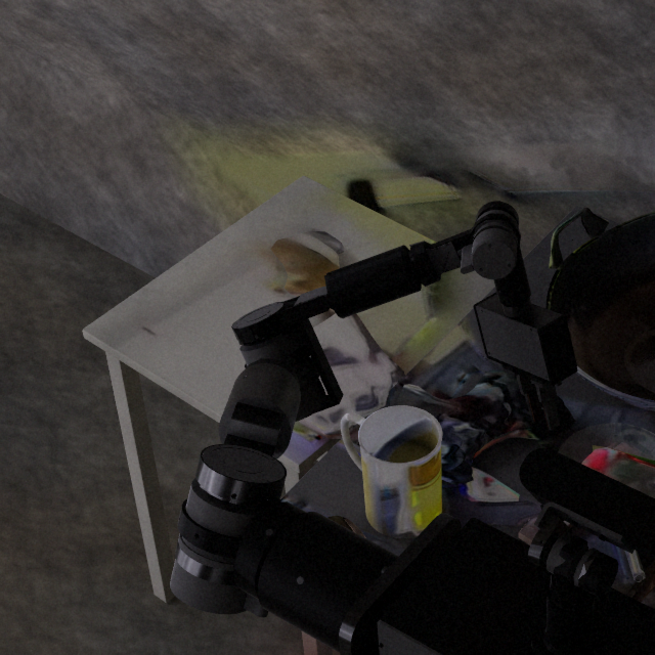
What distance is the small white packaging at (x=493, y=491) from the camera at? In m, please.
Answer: about 2.46 metres
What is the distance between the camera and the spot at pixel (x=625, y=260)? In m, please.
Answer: about 2.69 metres
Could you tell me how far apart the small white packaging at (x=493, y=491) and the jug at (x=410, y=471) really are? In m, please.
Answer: about 0.19 metres
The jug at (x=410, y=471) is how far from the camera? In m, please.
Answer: about 2.32 metres
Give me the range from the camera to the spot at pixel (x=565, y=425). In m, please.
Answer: about 2.52 metres
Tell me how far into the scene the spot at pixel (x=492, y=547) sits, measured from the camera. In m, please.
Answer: about 1.72 metres
